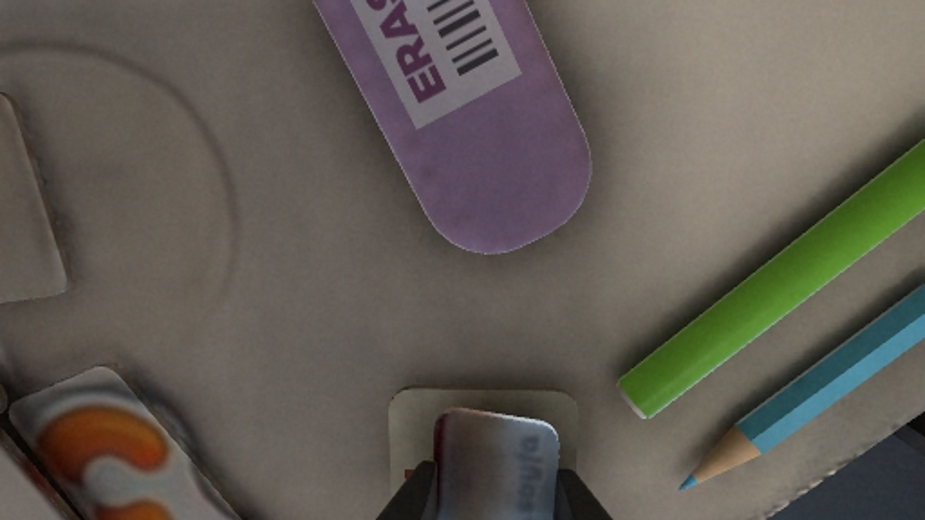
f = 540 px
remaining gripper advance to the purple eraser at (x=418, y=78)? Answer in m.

Something like 0.006 metres.

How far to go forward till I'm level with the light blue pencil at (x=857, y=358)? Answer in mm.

About 9 millimetres along the axis.

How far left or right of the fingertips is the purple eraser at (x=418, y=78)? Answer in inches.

It's 0.5 inches to the left.

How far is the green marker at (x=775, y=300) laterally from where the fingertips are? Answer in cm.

About 4.8 centimetres to the right.

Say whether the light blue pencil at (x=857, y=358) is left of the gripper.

Nope

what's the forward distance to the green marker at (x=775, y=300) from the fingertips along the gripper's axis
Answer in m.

Around 0.008 metres to go.

